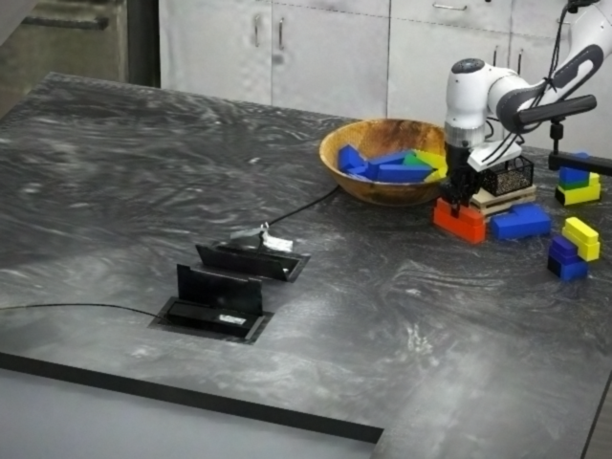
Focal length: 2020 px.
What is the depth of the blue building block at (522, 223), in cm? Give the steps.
Physical size ≈ 13.6 cm
Opposite edges: (492, 228), (551, 220)
Size in the image = sqrt((551 - 492)^2 + (228 - 220)^2) = 60 px
Depth = focal length * physical size / size in the image = 2020 * 13.6 / 60 = 457.9 cm
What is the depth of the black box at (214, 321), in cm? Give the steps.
Physical size ≈ 22.8 cm
Opposite edges: (158, 312), (263, 329)
Size in the image = sqrt((263 - 158)^2 + (329 - 312)^2) = 106 px
Depth = focal length * physical size / size in the image = 2020 * 22.8 / 106 = 434.5 cm
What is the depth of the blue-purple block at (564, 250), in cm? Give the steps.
Physical size ≈ 7.2 cm
Opposite edges: (552, 242), (579, 261)
Size in the image = sqrt((579 - 552)^2 + (261 - 242)^2) = 33 px
Depth = focal length * physical size / size in the image = 2020 * 7.2 / 33 = 440.7 cm
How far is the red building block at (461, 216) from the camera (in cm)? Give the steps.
Physical size ≈ 6.6 cm
Opposite edges: (453, 233), (466, 207)
Size in the image = sqrt((466 - 453)^2 + (233 - 207)^2) = 29 px
Depth = focal length * physical size / size in the image = 2020 * 6.6 / 29 = 459.7 cm
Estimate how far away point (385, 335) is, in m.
4.175
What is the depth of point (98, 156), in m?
4.874
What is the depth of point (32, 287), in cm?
431.7
